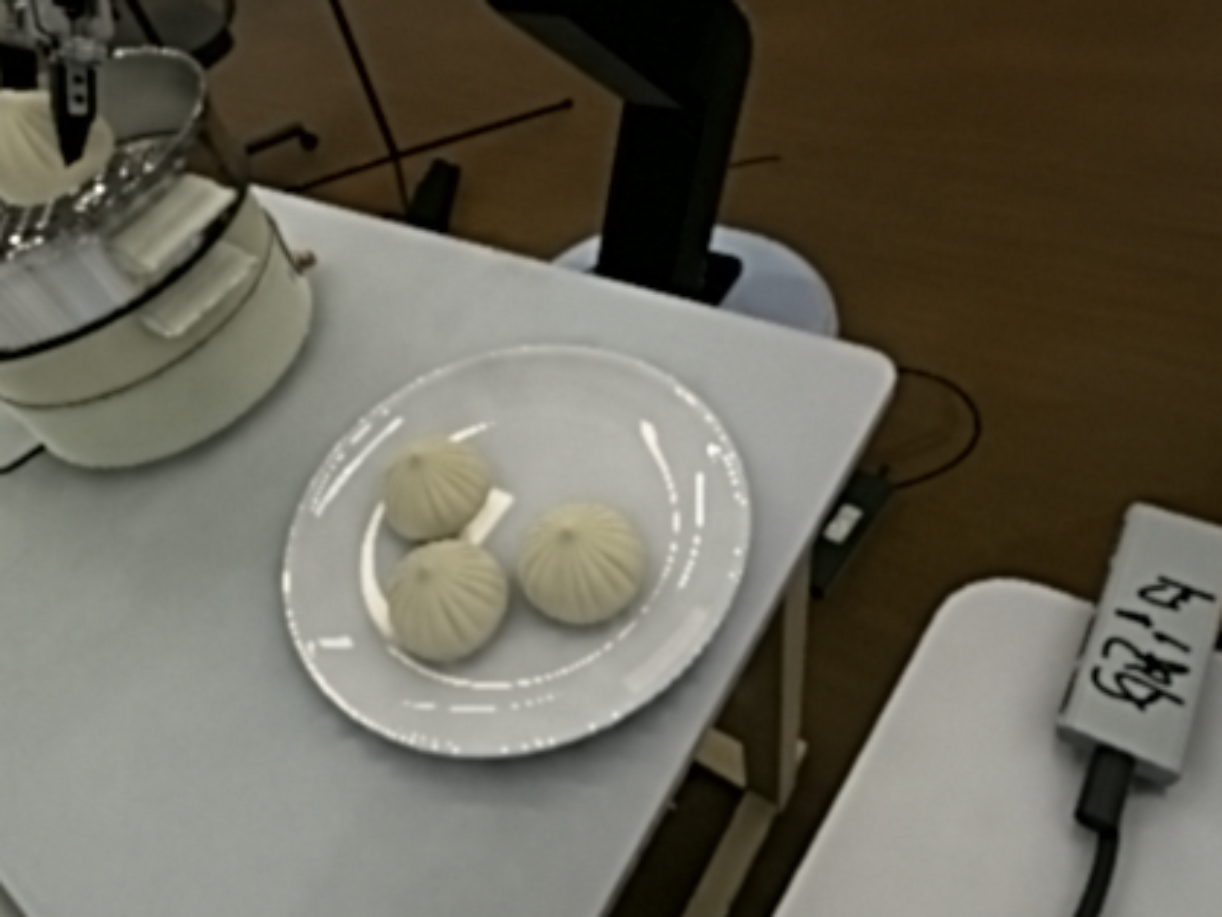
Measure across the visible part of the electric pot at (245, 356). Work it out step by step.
True size ≈ 26.0 cm
Edge pixels: (46, 447), (305, 276)
Size in pixels = √((305 - 46)² + (447 - 276)²) = 310 px
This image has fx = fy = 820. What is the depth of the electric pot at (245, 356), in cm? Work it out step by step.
Depth = focal length × true size / size in pixels = 820 × 26.0 / 310 = 68.8 cm
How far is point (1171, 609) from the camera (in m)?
0.239
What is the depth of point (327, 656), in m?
0.515
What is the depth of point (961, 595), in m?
0.267
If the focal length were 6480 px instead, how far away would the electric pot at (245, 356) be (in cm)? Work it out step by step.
Depth = focal length × true size / size in pixels = 6480 × 26.0 / 310 = 543.5 cm
